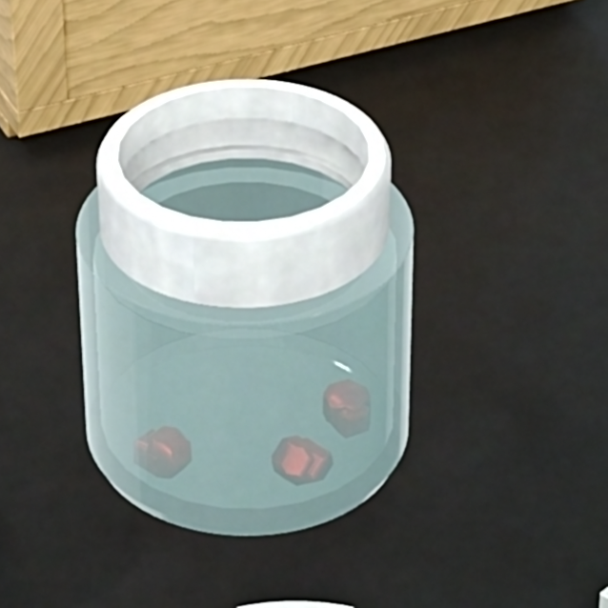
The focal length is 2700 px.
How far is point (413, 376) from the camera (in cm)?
47.6
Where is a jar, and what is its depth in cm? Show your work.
Position in the image: (212, 363)
Opposite edges: (244, 80), (244, 535)
Span in the image = 535 - 80 = 455 px
Physical span: about 7.5 cm
Depth = focal length * physical span / span in the image = 2700 * 7.5 / 455 = 44.5 cm
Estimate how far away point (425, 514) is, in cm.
44.5
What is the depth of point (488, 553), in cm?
43.6
